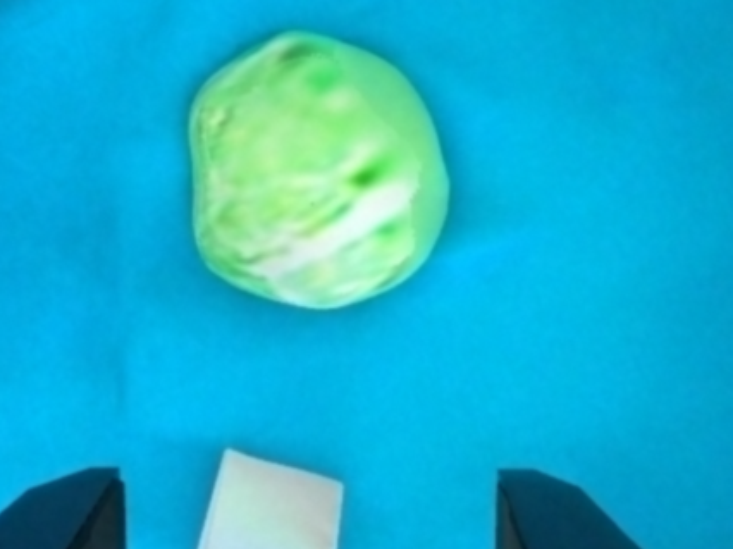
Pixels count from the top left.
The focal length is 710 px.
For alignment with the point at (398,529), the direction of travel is right.
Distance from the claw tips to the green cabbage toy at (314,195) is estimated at 0.06 meters.
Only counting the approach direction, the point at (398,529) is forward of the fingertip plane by 0.07 meters.
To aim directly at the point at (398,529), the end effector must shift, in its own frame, down.
